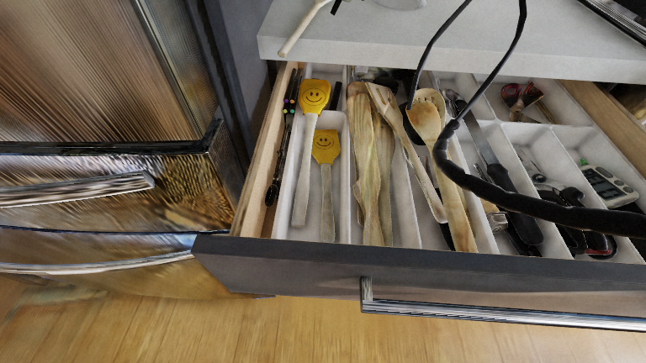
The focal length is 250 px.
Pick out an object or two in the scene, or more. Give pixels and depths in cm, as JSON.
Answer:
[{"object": "red handled scissors", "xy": [512, 102], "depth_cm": 57.3}, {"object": "wooden utensil", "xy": [384, 107], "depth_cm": 46.1}, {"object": "yellow utensil", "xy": [327, 143], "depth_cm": 47.9}, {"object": "drawer", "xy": [544, 281], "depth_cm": 24.9}, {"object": "wooden spatula", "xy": [368, 194], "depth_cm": 38.8}]

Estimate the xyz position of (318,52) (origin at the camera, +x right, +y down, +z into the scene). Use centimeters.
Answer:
(-0.8, -21.6, 42.4)

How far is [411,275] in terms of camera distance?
256 mm

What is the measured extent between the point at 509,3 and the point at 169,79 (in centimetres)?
67.8

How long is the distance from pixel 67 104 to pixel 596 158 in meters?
0.792

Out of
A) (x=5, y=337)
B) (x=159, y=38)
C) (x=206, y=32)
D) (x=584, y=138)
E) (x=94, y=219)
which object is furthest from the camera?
(x=5, y=337)

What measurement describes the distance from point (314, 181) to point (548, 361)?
117.0 cm

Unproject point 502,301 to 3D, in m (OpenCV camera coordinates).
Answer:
(0.224, 0.149, 0.316)

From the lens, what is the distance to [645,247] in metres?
0.360

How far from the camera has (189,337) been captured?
926 millimetres

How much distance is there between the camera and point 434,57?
42.0 centimetres

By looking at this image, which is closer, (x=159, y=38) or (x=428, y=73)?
(x=159, y=38)

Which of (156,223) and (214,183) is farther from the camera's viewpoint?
(156,223)

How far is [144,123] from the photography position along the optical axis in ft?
0.923

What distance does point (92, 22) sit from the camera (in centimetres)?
20.1

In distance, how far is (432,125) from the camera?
41.6 cm

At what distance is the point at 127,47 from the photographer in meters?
0.217

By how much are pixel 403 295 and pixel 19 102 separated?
46.7 centimetres
